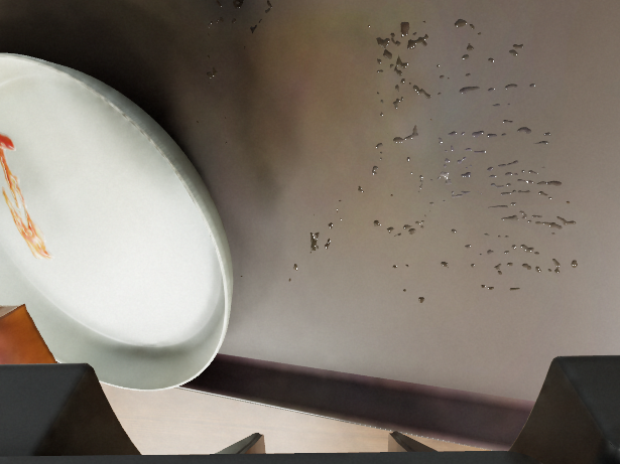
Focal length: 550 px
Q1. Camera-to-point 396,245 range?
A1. 22.2 cm or so.

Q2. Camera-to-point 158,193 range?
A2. 25.4 cm or so.

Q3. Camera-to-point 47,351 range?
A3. 19.4 cm or so.

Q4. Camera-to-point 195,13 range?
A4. 20.6 cm or so.

